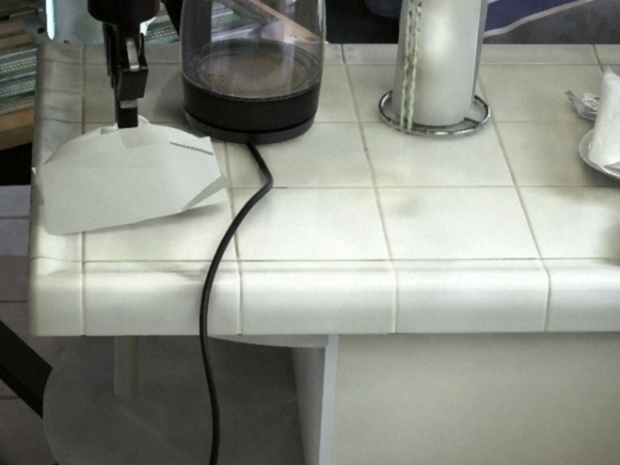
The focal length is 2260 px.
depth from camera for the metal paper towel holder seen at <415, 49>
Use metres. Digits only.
2.46
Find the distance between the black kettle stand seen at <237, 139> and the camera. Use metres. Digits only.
2.46
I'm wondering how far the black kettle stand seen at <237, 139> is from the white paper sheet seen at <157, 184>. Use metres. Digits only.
0.19
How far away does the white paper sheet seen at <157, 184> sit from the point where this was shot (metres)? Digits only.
2.29
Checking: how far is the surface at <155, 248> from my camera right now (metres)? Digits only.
2.26
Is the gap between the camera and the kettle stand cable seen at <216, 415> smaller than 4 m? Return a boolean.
true
